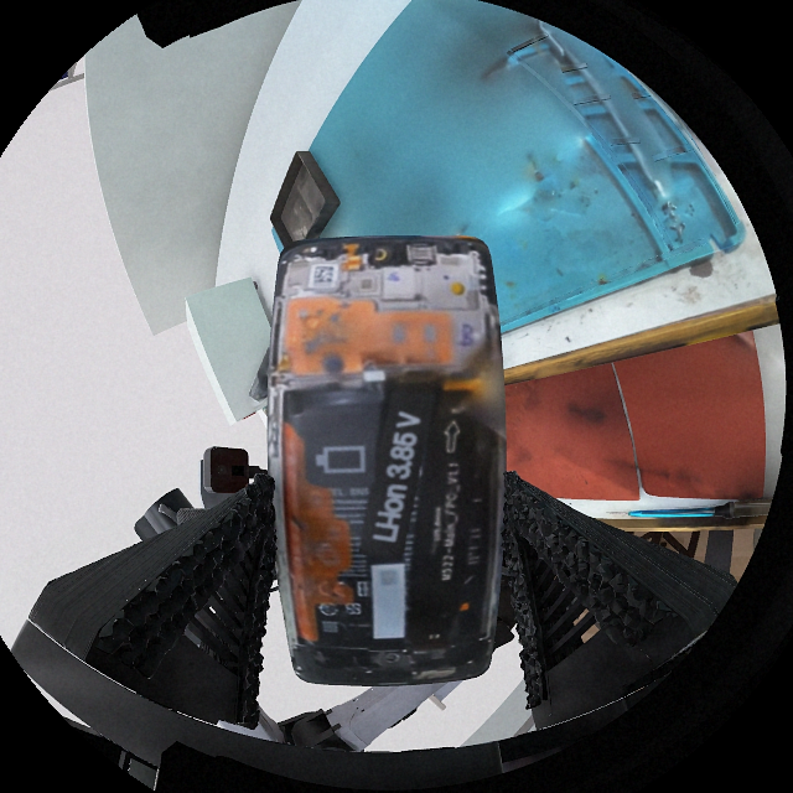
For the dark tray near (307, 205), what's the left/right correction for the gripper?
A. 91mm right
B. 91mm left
B
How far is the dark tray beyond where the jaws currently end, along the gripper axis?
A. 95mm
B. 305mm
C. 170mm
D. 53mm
B
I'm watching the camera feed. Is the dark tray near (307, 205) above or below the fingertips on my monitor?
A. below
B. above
B
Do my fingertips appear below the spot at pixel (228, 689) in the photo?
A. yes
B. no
B
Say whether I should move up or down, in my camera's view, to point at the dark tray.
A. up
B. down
A
